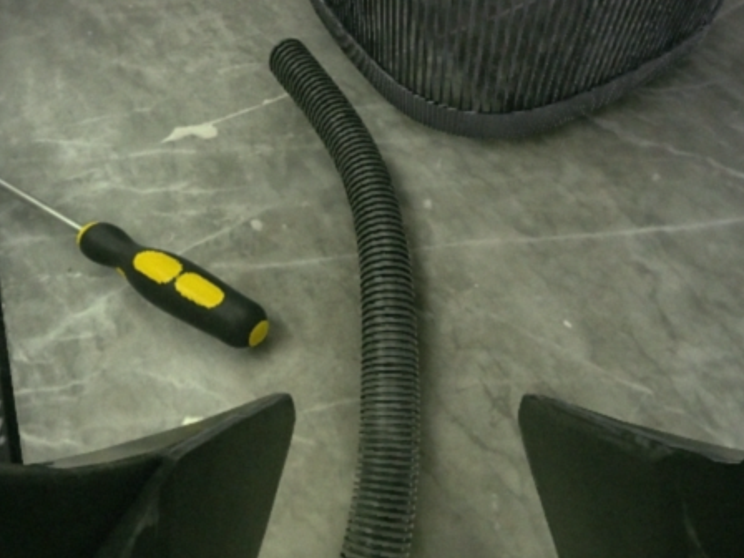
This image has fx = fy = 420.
How far away from the fingertips is the mesh trash bin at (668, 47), in centimeters?
27.2 centimetres
What lateral correction lines the TCP up with the dark grey ribbed tube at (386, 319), in centimeters?
0.9 centimetres to the left
Distance between end-effector fingertips and the surface at (117, 369), in centimeters?
16.1 centimetres
The surface at (527, 191): left or right of the hand?
right
Forward distance along the approach axis, fingertips to the dark grey ribbed tube, in centimeters?
5.7 centimetres
